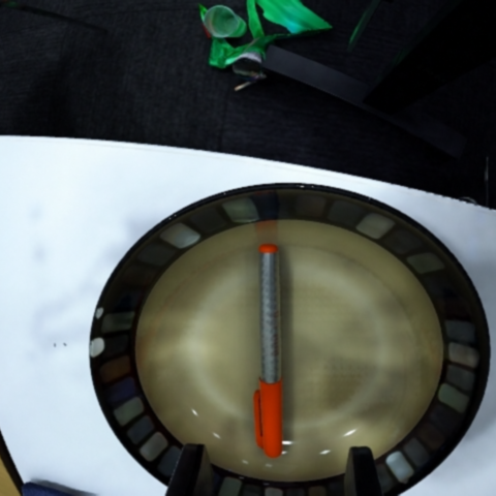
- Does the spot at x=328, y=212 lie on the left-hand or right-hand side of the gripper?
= right
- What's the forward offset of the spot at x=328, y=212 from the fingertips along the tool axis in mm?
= 62
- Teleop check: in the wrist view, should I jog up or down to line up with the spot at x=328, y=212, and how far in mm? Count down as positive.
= -72
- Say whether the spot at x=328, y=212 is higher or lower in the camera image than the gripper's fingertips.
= higher
